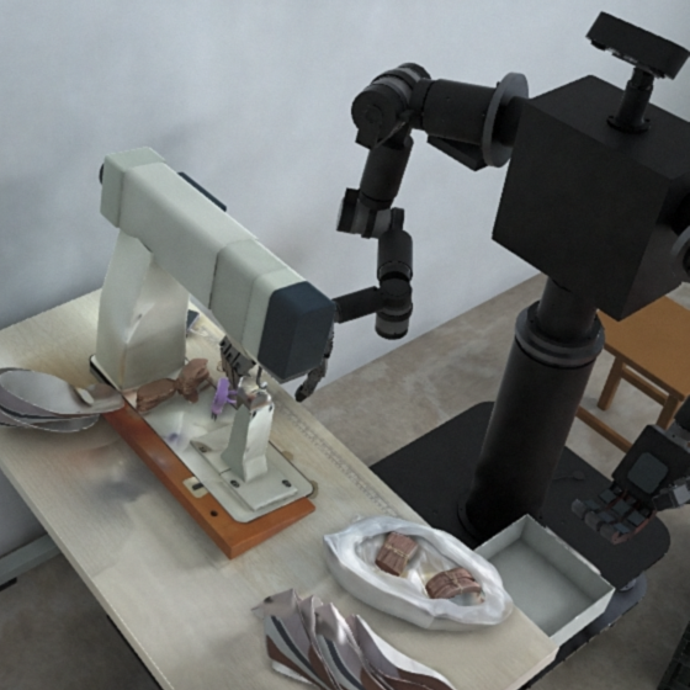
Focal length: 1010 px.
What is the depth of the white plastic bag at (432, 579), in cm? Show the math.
Physical size ≈ 32.2 cm
Edges: (324, 535), (511, 611)
Apparent size = √((511 − 324)² + (611 − 535)²) = 202 px
Distance from the camera = focal length × physical size ÷ apparent size = 1010 × 32.2 ÷ 202 = 161.0 cm
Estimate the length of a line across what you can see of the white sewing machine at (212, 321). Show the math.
Physical size ≈ 52.1 cm
Edges: (200, 497), (221, 203)
Apparent size = √((221 − 200)² + (497 − 203)²) = 295 px
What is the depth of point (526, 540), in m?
1.893
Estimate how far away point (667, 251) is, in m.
1.639
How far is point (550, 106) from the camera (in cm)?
165.4
